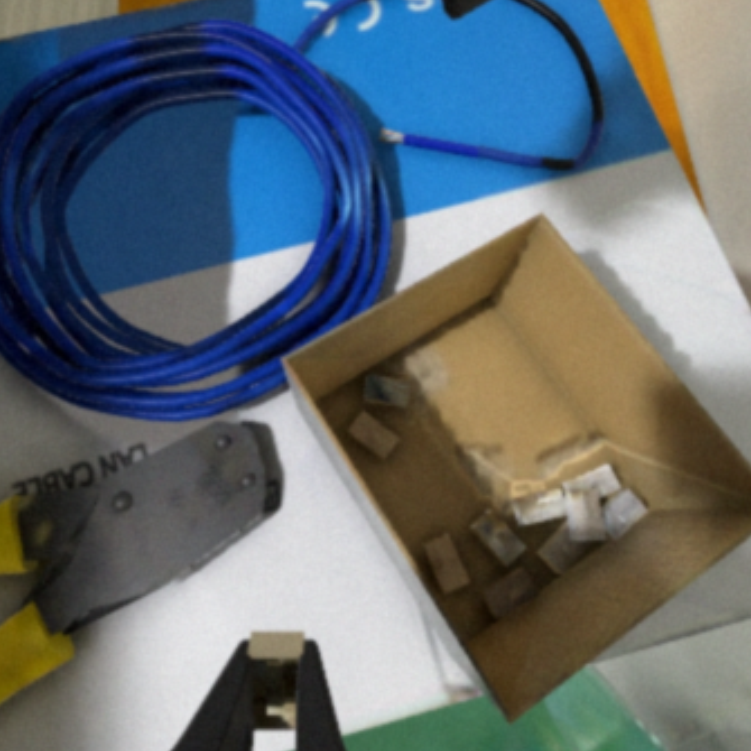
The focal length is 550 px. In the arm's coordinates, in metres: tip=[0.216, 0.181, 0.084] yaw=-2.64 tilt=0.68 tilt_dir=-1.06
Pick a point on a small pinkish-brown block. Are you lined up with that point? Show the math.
Small pinkish-brown block: at (379, 438)
Going straight down, the gripper lands at: (308, 592)
Error right in the image ~ 0.033 m
Error up in the image ~ 0.066 m
Image right, in the arm's axes = (cos(yaw), sin(yaw)) = (cos(-2.64), sin(-2.64)) = (-0.877, -0.481)
Image up, in the arm's axes = (-sin(yaw), cos(yaw)) = (0.481, -0.877)
Move = error right * image right + error up * image up = 0.033 * (-0.877, -0.481) + 0.066 * (0.481, -0.877) = (0.003, -0.074) m
Target = tip + move = (0.216, 0.181) + (0.003, -0.074) = (0.219, 0.107) m
Length of the move = sqrt(0.003**2 + (-0.074)**2) = 0.074 m
Lined up (within 0.02 m)? 0.074 >= 0.02, so no
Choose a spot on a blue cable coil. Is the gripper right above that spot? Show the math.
Blue cable coil: at (106, 384)
Going straight down, the gripper lands at: (308, 592)
Error right in the image ~ -0.090 m
Error up in the image ~ 0.089 m
Image right, in the arm's axes = (cos(yaw), sin(yaw)) = (cos(-2.64), sin(-2.64)) = (-0.877, -0.481)
Image up, in the arm's axes = (-sin(yaw), cos(yaw)) = (0.481, -0.877)
Move = error right * image right + error up * image up = -0.090 * (-0.877, -0.481) + 0.089 * (0.481, -0.877) = (0.122, -0.035) m
Target = tip + move = (0.216, 0.181) + (0.122, -0.035) = (0.338, 0.146) m
Length of the move = sqrt(0.122**2 + (-0.035)**2) = 0.127 m
Lined up (within 0.02 m)? 0.127 >= 0.02, so no
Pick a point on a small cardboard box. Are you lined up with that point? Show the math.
Small cardboard box: at (512, 355)
Going straight down, the gripper lands at: (308, 592)
Error right in the image ~ 0.099 m
Error up in the image ~ 0.109 m
Image right, in the arm's axes = (cos(yaw), sin(yaw)) = (cos(-2.64), sin(-2.64)) = (-0.877, -0.481)
Image up, in the arm's axes = (-sin(yaw), cos(yaw)) = (0.481, -0.877)
Move = error right * image right + error up * image up = 0.099 * (-0.877, -0.481) + 0.109 * (0.481, -0.877) = (-0.034, -0.143) m
Target = tip + move = (0.216, 0.181) + (-0.034, -0.143) = (0.182, 0.038) m
Length of the move = sqrt((-0.034)**2 + (-0.143)**2) = 0.147 m
Lined up (within 0.02 m)? 0.147 >= 0.02, so no
